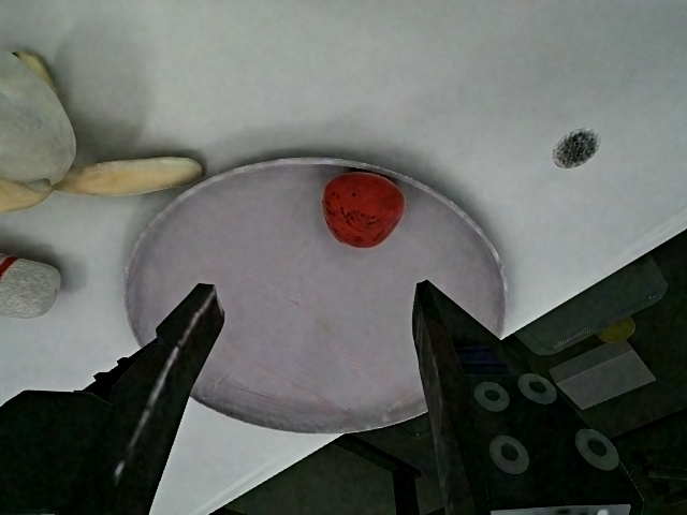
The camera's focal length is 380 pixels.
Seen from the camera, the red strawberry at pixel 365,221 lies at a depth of 19 cm.
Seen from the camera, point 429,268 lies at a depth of 26 cm.
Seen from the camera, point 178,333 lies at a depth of 9 cm.
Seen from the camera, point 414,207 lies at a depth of 23 cm.
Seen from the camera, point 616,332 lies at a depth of 108 cm.
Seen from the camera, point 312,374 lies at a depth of 33 cm.
